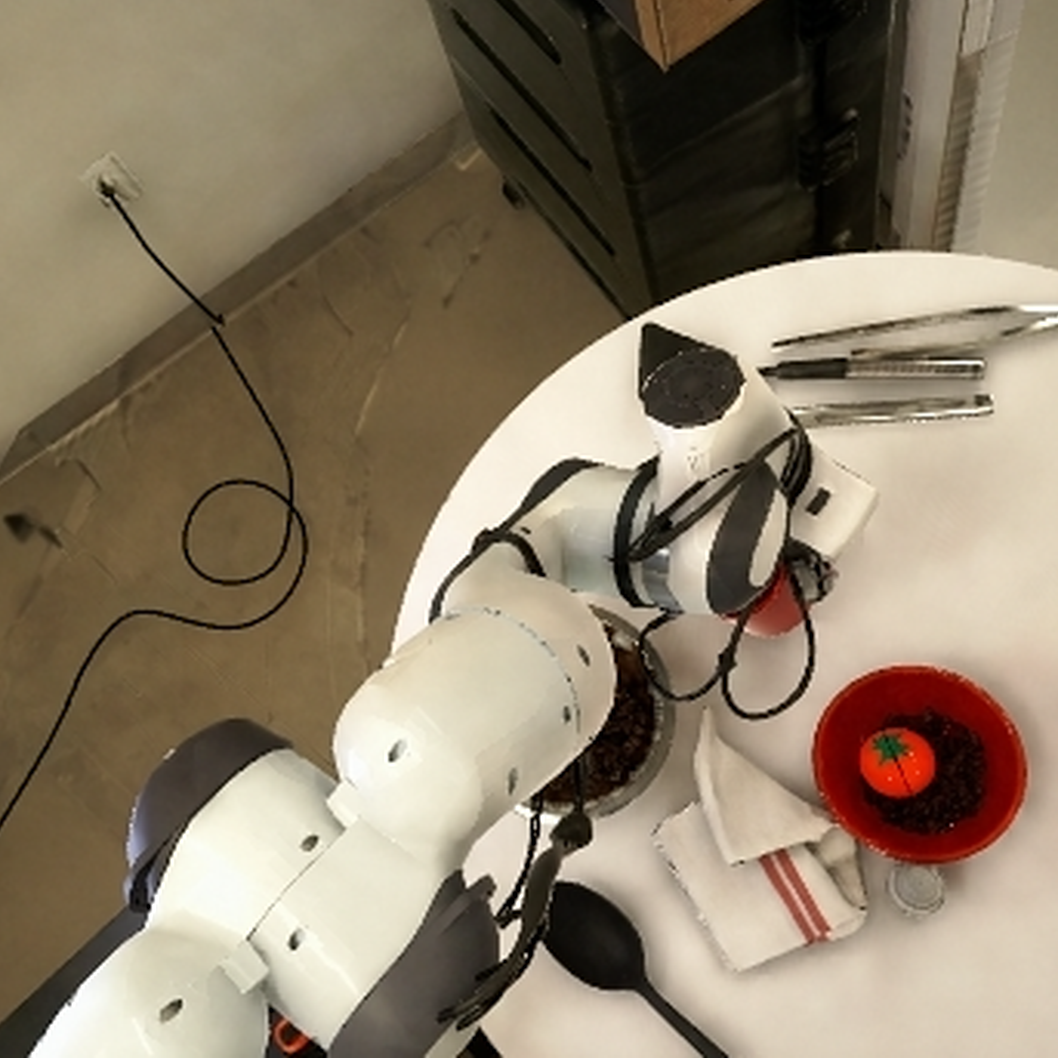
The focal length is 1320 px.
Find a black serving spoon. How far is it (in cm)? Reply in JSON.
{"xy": [578, 948], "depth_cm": 118.1}
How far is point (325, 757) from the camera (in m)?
2.099
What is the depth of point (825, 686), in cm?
119.4
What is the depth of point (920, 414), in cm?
124.3
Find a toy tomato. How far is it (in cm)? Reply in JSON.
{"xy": [917, 769], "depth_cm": 109.1}
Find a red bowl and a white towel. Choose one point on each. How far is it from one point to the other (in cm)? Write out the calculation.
Red bowl: pixel (865, 704), depth ~ 115.4 cm
White towel: pixel (726, 859), depth ~ 111.1 cm
Gap in the image plane ~ 18.2 cm
Depth gap = 115.4 - 111.1 = 4.3 cm
Straight-line distance = sqrt(gap in the image plane**2 + depth gap**2) = sqrt(18.2**2 + 4.3**2) = 18.7 cm
